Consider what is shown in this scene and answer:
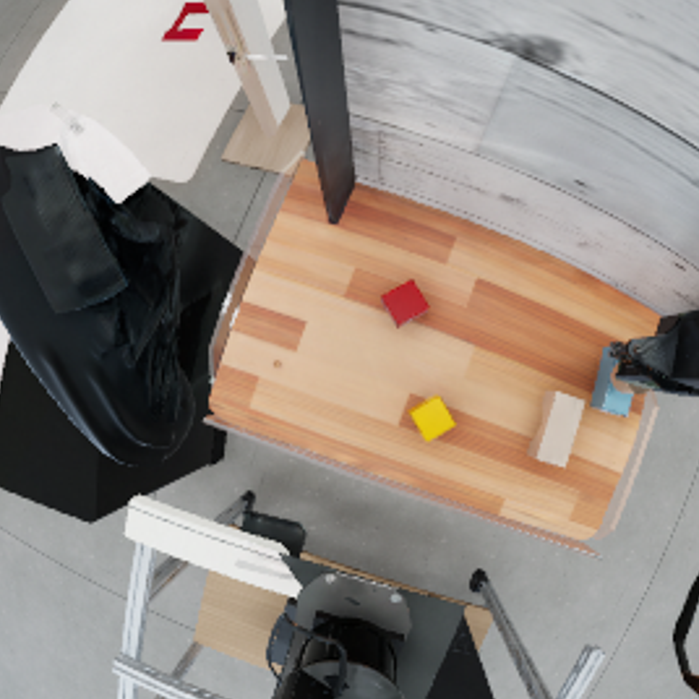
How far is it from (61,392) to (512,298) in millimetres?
479

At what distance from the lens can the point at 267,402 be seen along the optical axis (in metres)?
0.417

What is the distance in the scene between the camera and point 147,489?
61.1cm

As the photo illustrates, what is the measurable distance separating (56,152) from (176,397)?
1.216 feet

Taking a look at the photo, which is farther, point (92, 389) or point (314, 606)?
point (92, 389)

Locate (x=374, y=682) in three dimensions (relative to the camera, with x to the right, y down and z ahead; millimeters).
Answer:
(12, 243, 282)

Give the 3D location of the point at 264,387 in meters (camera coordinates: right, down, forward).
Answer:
(-0.077, 0.033, 0.419)

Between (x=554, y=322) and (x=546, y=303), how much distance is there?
0.019 meters

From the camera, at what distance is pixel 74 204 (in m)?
0.458

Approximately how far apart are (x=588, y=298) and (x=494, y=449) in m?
0.172

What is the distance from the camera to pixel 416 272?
0.416 meters

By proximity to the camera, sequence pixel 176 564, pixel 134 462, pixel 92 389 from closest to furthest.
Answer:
pixel 92 389 → pixel 134 462 → pixel 176 564

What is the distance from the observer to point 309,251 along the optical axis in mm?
425

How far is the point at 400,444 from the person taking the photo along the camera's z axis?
406mm

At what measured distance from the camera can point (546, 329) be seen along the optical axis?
1.327 feet

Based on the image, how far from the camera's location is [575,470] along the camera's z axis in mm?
393

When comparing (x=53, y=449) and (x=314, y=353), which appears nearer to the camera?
(x=314, y=353)

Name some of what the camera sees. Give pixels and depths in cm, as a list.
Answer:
- black crumpled fabric (53, 277): 45.0 cm
